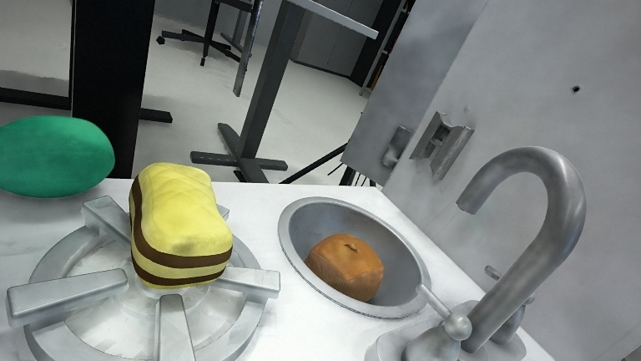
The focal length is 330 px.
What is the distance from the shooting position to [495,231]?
347 mm

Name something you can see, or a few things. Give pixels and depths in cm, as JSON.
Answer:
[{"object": "tap spout", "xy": [512, 290], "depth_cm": 21.1}, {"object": "green round plushy", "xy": [56, 161], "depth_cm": 20.9}, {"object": "tap knob", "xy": [456, 326], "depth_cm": 19.0}, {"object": "yellow plushy", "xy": [199, 251], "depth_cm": 17.2}]

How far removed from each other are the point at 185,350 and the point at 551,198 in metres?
0.225

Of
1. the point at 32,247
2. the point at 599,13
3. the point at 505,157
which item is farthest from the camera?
the point at 599,13

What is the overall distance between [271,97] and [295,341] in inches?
41.17

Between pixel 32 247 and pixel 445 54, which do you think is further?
pixel 445 54

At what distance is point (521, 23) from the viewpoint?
0.333 m

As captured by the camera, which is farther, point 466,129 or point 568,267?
point 466,129

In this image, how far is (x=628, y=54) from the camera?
0.268 m

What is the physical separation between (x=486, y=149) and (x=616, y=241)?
0.137 metres

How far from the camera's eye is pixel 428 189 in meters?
0.412

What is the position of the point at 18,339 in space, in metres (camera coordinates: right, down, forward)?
(-0.146, 0.077, 0.158)

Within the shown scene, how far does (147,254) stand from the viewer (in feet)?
0.545

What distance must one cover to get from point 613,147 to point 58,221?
43.1 cm

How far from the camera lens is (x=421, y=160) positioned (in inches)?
16.58

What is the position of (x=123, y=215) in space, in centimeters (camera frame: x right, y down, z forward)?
(-13.0, 2.3, 21.4)

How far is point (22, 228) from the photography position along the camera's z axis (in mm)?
207

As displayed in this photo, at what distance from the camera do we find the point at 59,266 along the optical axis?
0.184m
